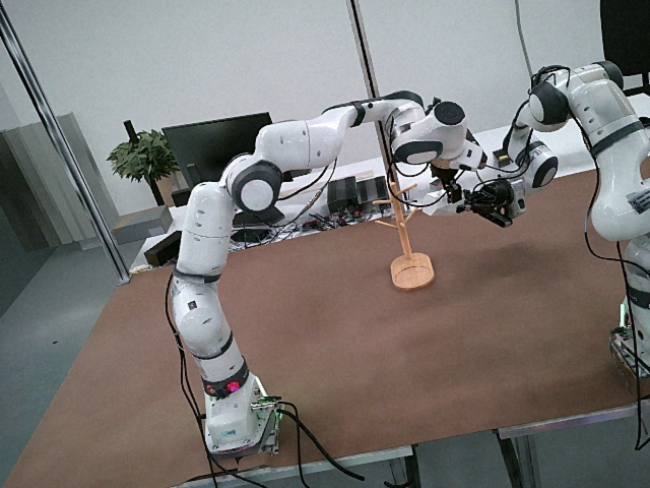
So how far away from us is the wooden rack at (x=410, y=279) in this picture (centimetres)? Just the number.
205
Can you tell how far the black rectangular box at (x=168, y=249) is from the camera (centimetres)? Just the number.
270
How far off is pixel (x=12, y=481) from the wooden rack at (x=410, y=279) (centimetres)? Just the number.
128
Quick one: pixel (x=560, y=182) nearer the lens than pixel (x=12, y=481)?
No.
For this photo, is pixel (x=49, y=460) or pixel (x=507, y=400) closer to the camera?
pixel (x=507, y=400)
